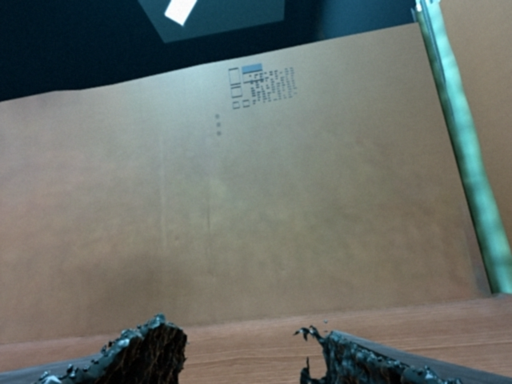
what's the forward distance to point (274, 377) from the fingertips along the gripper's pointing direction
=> 0.282 meters.
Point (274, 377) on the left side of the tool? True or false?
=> false
